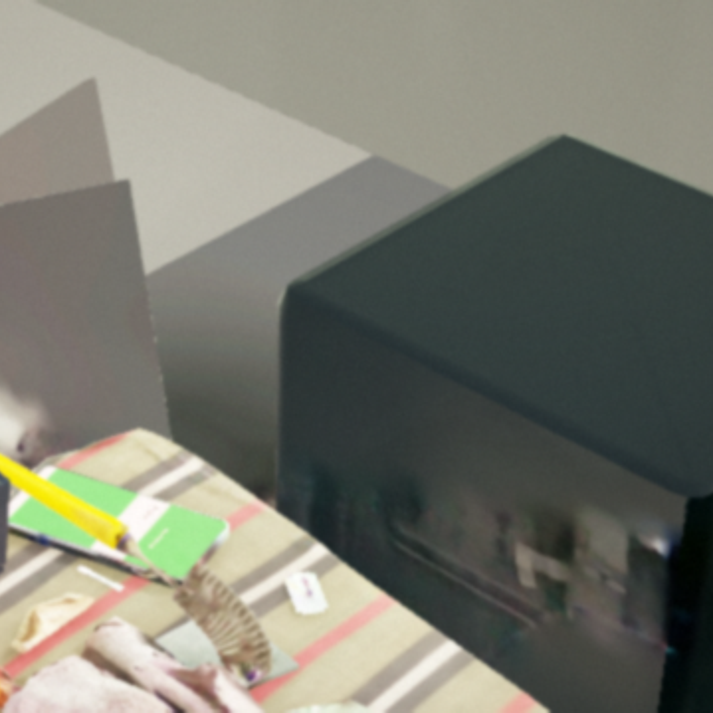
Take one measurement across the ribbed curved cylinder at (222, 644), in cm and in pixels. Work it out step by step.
True size ≈ 8.1 cm
Endpoints: (172, 595), (261, 683)
Apparent size = sqrt((261 - 172)^2 + (683 - 595)^2) = 125 px
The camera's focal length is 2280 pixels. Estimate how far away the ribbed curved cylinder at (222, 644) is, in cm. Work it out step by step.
Depth = focal length * true size / apparent size = 2280 * 8.1 / 125 = 147.7 cm
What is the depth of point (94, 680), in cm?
146.0
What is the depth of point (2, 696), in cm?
145.4
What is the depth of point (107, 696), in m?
1.444
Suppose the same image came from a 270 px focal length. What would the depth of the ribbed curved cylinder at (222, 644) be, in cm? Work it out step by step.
Depth = focal length * true size / apparent size = 270 * 8.1 / 125 = 17.5 cm
